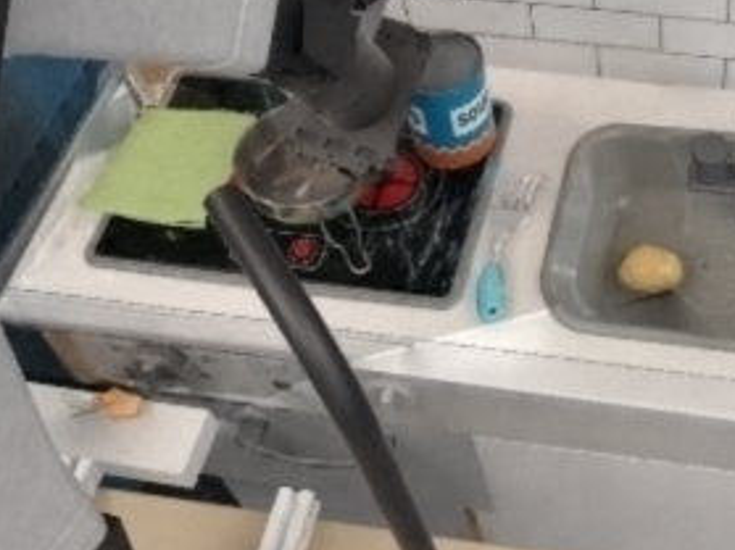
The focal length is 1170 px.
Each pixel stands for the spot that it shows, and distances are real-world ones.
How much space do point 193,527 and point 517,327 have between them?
0.792 ft

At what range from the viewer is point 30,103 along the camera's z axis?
109.8 centimetres

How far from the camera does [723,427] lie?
29.24 inches

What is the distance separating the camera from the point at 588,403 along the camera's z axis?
766 millimetres

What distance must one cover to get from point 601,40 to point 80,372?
0.466 metres

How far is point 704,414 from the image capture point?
0.738 meters

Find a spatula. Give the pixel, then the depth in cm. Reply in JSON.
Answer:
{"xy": [491, 298], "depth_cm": 81.1}

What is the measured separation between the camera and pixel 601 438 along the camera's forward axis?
0.815m

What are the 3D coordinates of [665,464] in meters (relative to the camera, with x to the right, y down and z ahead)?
(0.214, 0.138, 0.829)

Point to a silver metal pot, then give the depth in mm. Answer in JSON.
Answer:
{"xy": [256, 161], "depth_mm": 898}

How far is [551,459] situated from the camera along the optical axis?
2.856 ft

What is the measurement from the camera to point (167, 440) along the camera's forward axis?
2.427 feet

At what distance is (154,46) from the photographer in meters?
0.514

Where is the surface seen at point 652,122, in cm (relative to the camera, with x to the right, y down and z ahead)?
(21.9, -11.8, 88.0)
